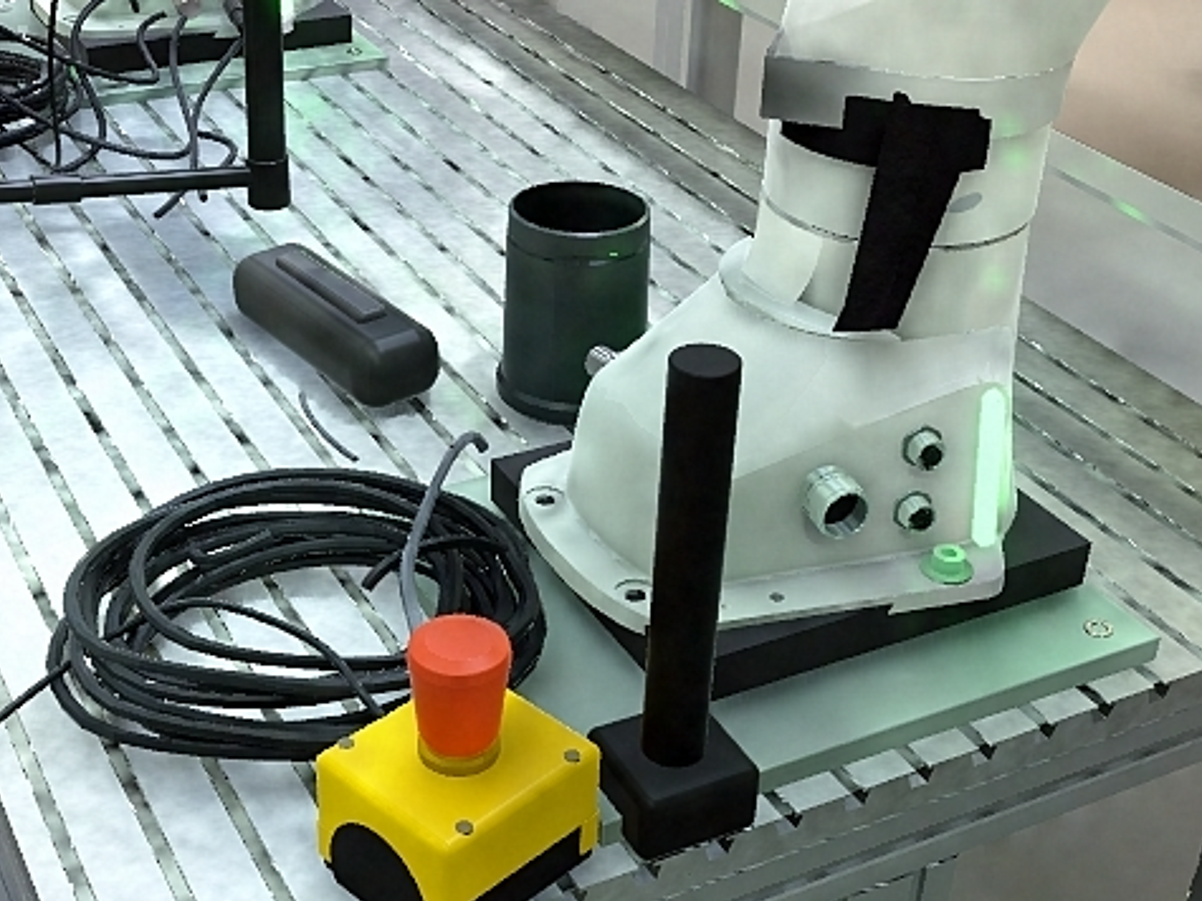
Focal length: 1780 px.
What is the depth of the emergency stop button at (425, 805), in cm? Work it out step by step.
True span ≈ 9.4 cm
Edge pixels: (334, 880), (541, 711)
Span in pixels = √((541 - 334)² + (880 - 711)²) = 267 px
Distance = focal length × true span / span in pixels = 1780 × 9.4 / 267 = 62.7 cm
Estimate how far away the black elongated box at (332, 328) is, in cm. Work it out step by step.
True span ≈ 5.2 cm
Edge pixels: (306, 363), (364, 286)
Span in pixels = √((364 - 306)² + (363 - 286)²) = 96 px
Distance = focal length × true span / span in pixels = 1780 × 5.2 / 96 = 96.4 cm
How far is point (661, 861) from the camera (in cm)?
64.9
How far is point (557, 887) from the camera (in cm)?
63.6
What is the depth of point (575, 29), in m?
1.45
